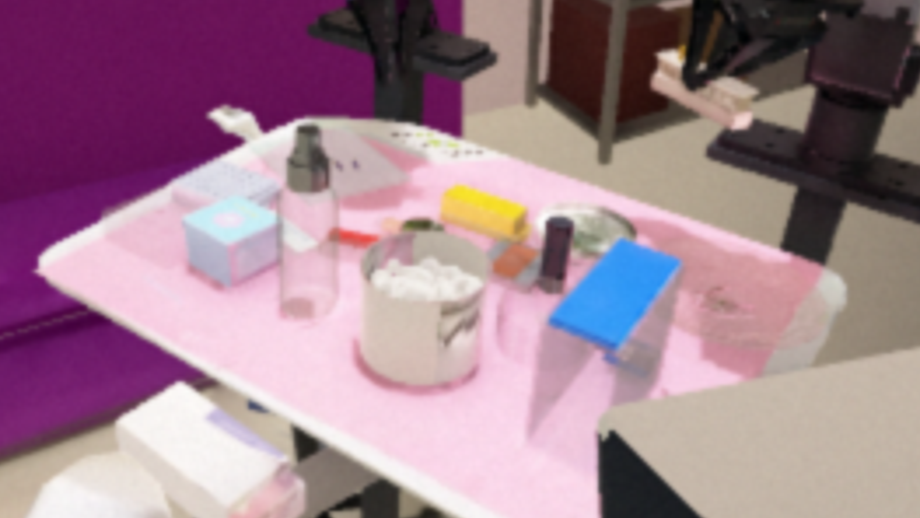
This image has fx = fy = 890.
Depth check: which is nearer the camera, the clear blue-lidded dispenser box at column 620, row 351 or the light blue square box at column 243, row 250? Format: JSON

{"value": "clear blue-lidded dispenser box"}

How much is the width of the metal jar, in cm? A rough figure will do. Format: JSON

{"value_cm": 7}

